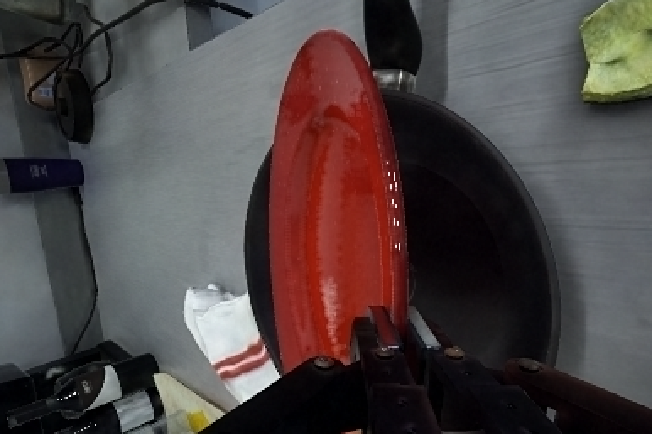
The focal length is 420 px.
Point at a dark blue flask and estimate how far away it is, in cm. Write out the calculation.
Position in the image: (24, 181)
Opposite edges: (35, 157), (35, 192)
Span in pixels = 192 − 157 = 35 px
Real span ≈ 7.7 cm
Distance from the camera = focal length × real span / span in pixels = 420 × 7.7 / 35 = 92.4 cm
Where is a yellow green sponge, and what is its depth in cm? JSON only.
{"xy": [622, 59], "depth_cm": 23.1}
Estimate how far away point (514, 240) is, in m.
0.301
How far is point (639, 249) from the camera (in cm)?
25.4
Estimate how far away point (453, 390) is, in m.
0.108
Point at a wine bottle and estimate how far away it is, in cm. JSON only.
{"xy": [103, 429], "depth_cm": 84.4}
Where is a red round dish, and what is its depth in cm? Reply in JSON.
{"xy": [352, 218], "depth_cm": 23.8}
